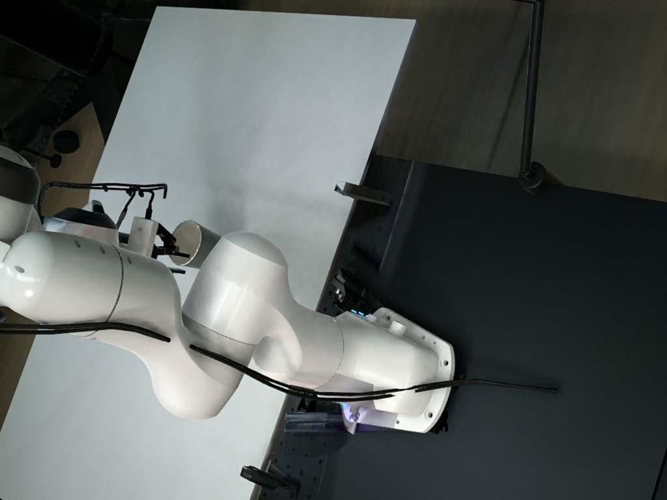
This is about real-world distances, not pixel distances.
The estimated distance from pixel (84, 215) to pixel (157, 73) is 0.8m.
The real-world distance between pixel (129, 485) and pixel (118, 195) is approximately 0.7m.
As for pixel (241, 91) and pixel (417, 398), the farther away is pixel (241, 91).
The straight-line distance between pixel (417, 398) and pixel (241, 91) is 0.9m.
The distance between the camera and pixel (84, 215) comes out to 1.3m.
Looking at pixel (118, 195) and pixel (129, 485), what sits nearer the lens is pixel (129, 485).
